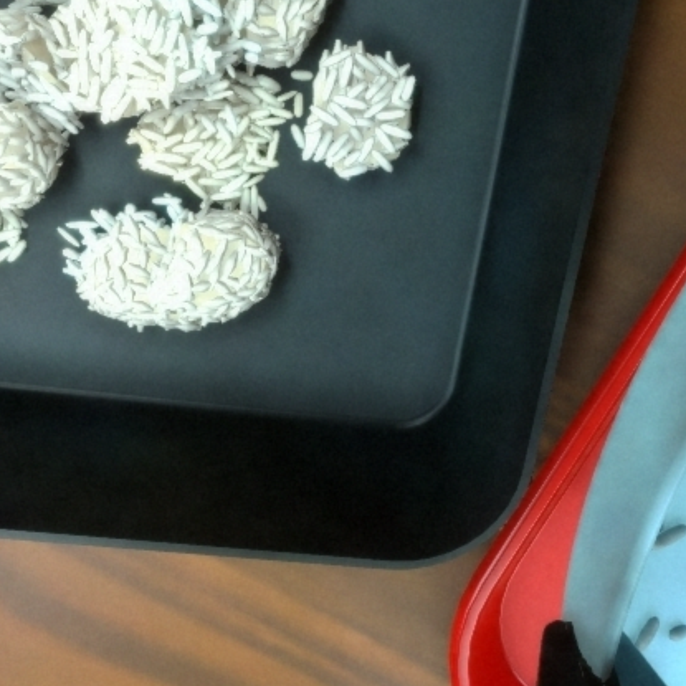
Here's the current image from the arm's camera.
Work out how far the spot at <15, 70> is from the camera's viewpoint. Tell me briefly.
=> The spot at <15, 70> lies at roughly 17.6 cm from the camera.
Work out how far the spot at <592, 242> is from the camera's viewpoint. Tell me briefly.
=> The spot at <592, 242> lies at roughly 21.0 cm from the camera.
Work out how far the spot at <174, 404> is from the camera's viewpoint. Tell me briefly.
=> The spot at <174, 404> lies at roughly 22.1 cm from the camera.
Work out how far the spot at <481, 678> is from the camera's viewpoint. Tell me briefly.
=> The spot at <481, 678> lies at roughly 23.9 cm from the camera.
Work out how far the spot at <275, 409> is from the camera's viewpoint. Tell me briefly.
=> The spot at <275, 409> lies at roughly 22.2 cm from the camera.
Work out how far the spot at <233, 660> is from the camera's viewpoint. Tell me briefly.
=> The spot at <233, 660> lies at roughly 25.5 cm from the camera.
